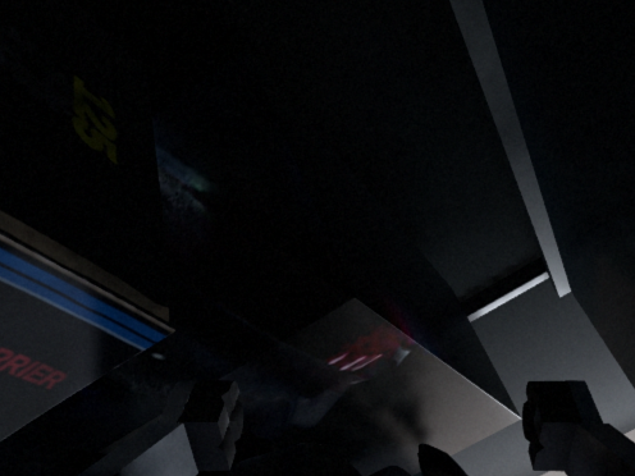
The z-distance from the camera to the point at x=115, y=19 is 31.9 cm.
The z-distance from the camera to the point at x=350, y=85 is 42.2 cm.
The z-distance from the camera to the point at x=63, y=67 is 18.1 cm.
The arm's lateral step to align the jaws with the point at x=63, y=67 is 10.4 cm left.
